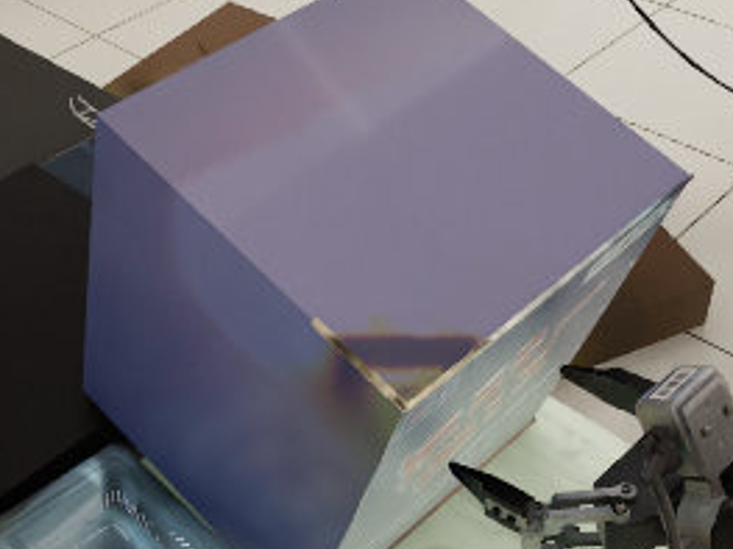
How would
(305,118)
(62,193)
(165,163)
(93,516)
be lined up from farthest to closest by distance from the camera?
1. (62,193)
2. (93,516)
3. (305,118)
4. (165,163)

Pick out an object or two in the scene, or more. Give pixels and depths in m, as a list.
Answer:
- carton (338, 285): 0.572 m

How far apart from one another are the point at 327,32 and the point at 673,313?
67.7 cm

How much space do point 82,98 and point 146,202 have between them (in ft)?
2.03

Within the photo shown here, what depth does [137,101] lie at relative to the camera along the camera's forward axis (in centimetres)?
61.5

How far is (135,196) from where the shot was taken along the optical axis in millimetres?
619

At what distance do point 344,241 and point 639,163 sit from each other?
0.607 feet

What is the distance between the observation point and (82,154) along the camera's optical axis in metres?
1.09

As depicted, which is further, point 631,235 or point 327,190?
point 631,235

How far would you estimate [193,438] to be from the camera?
0.72 metres

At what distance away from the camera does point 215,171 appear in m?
0.60

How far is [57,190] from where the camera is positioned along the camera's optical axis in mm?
1010

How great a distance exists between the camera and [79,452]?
797 millimetres

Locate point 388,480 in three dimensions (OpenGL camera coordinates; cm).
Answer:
(1.2, -10.8, -62.7)

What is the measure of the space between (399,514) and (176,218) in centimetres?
24.6

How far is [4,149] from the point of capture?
3.697ft

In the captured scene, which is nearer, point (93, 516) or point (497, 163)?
point (497, 163)

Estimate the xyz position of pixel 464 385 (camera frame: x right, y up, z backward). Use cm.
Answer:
(4.9, -5.6, -60.1)
